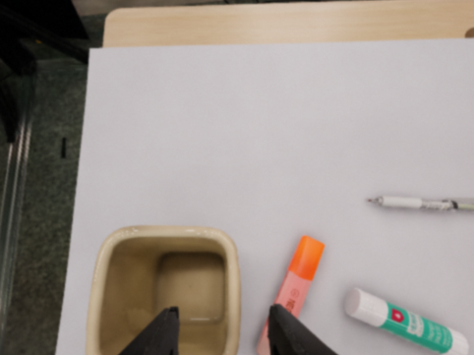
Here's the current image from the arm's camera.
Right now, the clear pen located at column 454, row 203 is 289 millimetres from the gripper tips.
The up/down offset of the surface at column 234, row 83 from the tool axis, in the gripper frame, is 116 millimetres up.
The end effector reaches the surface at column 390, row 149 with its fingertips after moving 197 millimetres to the right, 41 millimetres up and 204 millimetres forward.
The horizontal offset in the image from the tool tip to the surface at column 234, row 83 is 17 millimetres to the right.
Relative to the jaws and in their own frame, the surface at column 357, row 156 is 157 millimetres to the right, 34 millimetres up and 200 millimetres forward.
